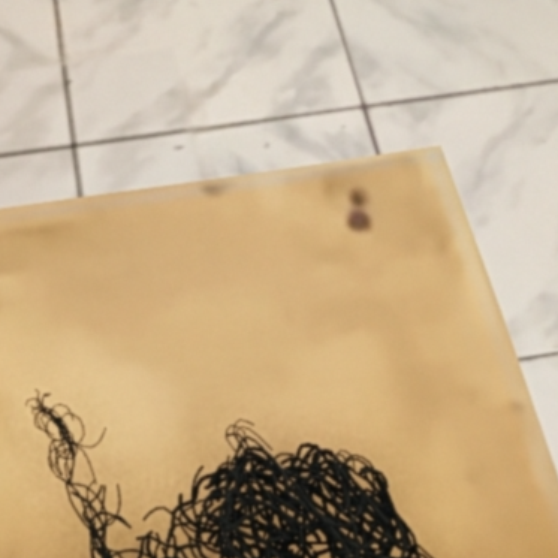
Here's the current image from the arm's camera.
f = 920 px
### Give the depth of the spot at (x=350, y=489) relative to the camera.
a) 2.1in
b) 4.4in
b)

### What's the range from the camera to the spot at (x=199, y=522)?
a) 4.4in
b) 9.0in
a)

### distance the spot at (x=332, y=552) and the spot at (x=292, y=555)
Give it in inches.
0.2in.

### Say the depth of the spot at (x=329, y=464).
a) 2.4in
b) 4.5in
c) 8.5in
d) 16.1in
b)

